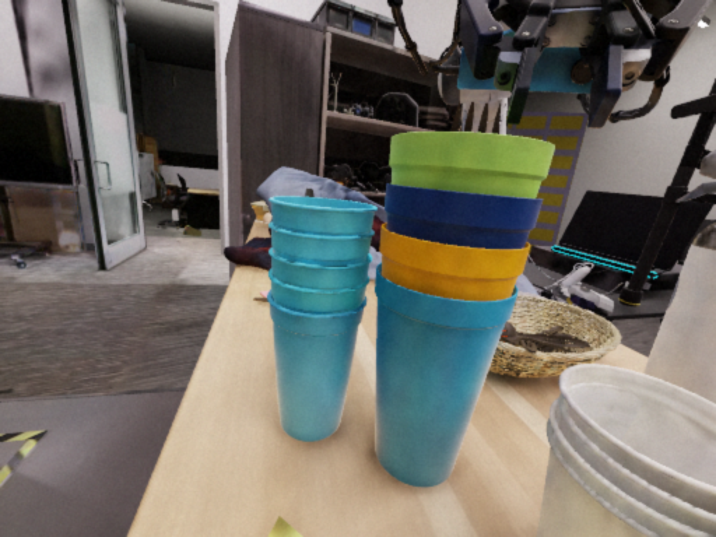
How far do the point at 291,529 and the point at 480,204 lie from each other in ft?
0.518

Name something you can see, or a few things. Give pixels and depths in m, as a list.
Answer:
- green cup [463, 154]: 0.148 m
- orange cup [420, 273]: 0.173 m
- navy cup [460, 210]: 0.154 m

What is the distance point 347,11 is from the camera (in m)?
1.560

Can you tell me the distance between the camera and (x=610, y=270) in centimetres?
114.7

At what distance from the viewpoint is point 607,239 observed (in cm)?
122.0

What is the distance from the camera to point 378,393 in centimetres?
22.4

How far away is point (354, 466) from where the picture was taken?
235 millimetres

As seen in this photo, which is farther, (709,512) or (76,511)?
(76,511)

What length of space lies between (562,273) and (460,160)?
4.715 feet

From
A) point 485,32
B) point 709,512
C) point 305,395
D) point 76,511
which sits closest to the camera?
point 709,512

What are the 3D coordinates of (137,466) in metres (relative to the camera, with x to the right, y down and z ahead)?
(-0.880, 0.790, 1.257)

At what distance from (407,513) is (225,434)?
14.8 cm

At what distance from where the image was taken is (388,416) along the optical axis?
0.705 feet

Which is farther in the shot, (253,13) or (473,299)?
(253,13)

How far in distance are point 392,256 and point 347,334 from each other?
75 millimetres

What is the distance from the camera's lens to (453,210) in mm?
155

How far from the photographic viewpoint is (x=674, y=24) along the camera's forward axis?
0.510ft

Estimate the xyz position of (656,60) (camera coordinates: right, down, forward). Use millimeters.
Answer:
(159, -110, 167)
